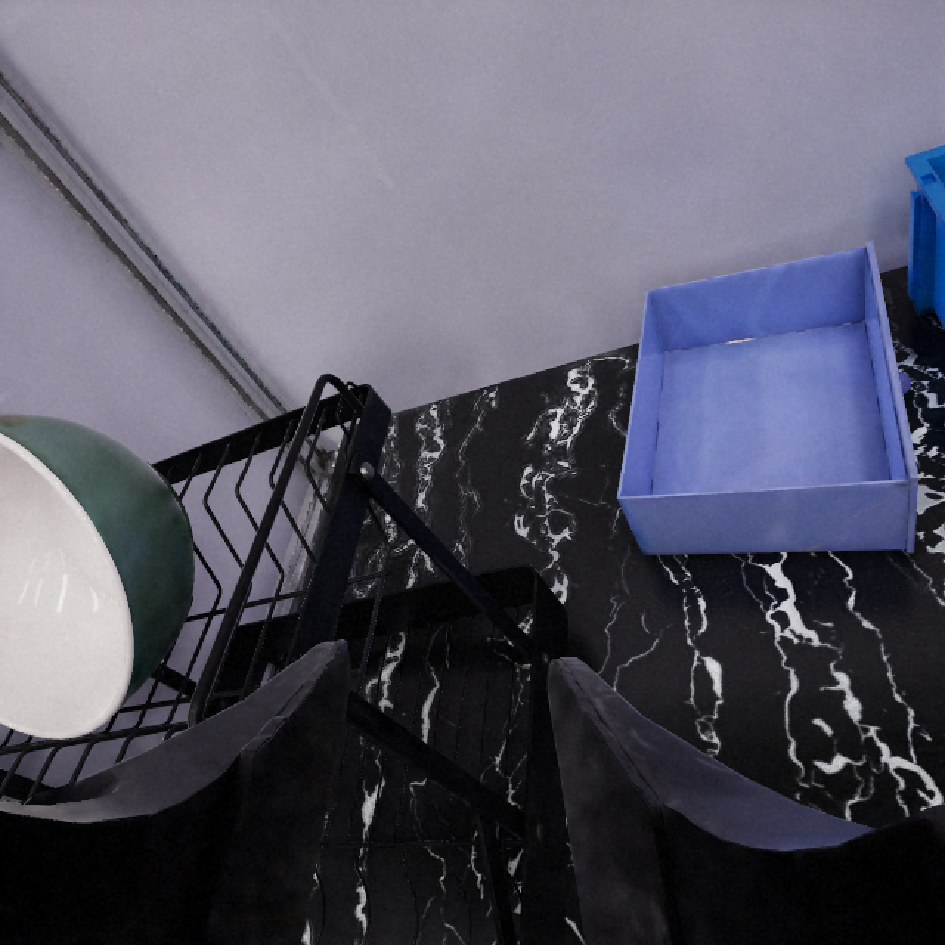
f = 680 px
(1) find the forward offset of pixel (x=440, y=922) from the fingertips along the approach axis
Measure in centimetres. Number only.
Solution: 4.1
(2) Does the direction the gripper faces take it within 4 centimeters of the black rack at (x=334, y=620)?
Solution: no
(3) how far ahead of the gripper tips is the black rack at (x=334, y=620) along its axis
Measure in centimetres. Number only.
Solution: 7.3
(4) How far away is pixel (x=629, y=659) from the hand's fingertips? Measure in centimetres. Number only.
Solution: 33.8
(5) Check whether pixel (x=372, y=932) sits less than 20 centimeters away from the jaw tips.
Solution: no
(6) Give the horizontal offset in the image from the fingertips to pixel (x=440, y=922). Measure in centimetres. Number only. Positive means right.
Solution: -1.4
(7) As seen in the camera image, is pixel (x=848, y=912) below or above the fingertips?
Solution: below
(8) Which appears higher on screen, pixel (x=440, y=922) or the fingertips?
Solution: the fingertips
